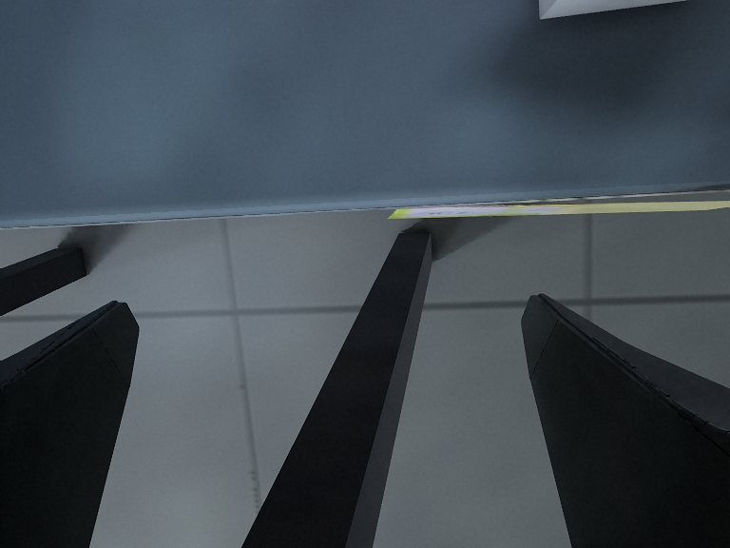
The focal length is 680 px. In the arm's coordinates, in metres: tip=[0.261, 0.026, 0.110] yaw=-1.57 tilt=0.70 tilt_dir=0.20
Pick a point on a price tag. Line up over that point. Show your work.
Price tag: at (438, 211)
Spot straight below the gripper: (388, 207)
Error right in the picture: about 0.018 m
Error up in the picture: about -0.006 m
Picture right, in the arm's axes = (cos(yaw), sin(yaw)) = (cos(-1.57), sin(-1.57)) = (0.001, -1.000)
Picture up, in the arm's axes = (-sin(yaw), cos(yaw)) = (1.000, 0.001)
Move = error right * picture right + error up * picture up = 0.018 * (0.001, -1.000) + (-0.006) * (1.000, 0.001) = (-0.006, -0.018) m
Target = tip + move = (0.261, 0.026) + (-0.006, -0.018) = (0.255, 0.008) m
Distance to move = sqrt((-0.006)^2 + (-0.018)^2) = 0.019 m
Lined up to begin with (within 0.02 m)? 0.019 < 0.02, so yes
